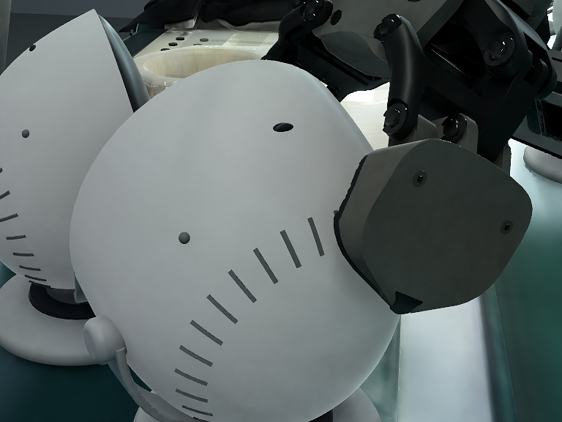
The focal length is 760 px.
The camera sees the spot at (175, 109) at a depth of 230 mm.
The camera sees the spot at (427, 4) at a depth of 222 mm.
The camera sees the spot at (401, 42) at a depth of 216 mm.
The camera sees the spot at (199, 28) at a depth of 970 mm.
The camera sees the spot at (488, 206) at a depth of 216 mm.
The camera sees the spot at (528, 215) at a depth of 225 mm.
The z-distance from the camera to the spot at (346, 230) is 201 mm.
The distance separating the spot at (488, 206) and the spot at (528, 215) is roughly 18 mm.
